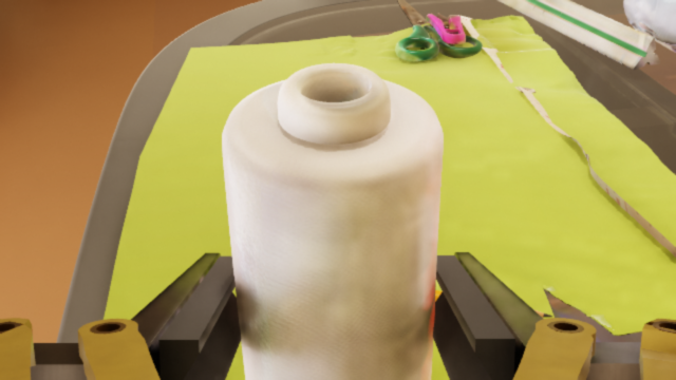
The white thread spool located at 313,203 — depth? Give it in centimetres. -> About 13.6 centimetres.
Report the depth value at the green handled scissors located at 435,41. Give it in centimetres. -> About 53.3 centimetres.
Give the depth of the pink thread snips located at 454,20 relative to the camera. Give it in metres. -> About 0.556 metres.
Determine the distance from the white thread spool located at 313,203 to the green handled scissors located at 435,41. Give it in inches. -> About 16.6 inches.
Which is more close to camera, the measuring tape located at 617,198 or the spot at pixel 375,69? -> The measuring tape located at 617,198.
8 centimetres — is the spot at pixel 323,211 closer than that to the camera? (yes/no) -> No.
